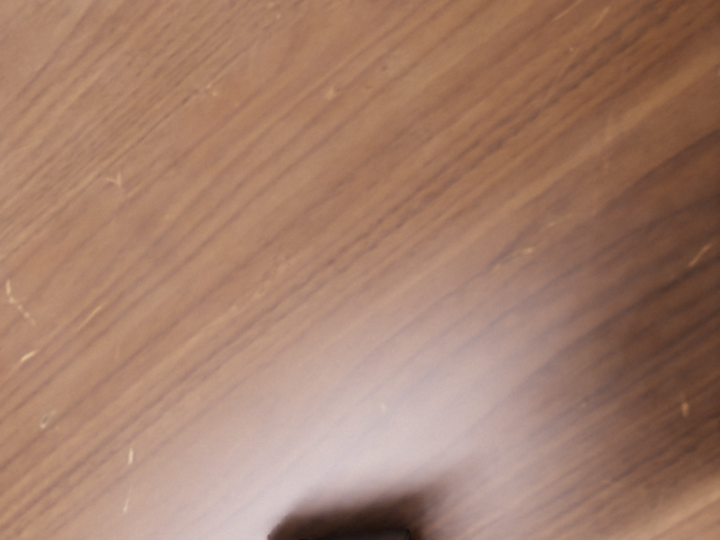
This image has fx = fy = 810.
[request] Say the depth of the surface at (478, 399). Use mm.
[reply] The camera is 261 millimetres from the surface at (478, 399).
[request] What's the z-distance of the surface at (265, 539) from the camera (mm)?
[reply] About 279 millimetres from the camera.
[request] What is the depth value of the surface at (80, 341) (mm)?
[reply] The depth is 292 millimetres.
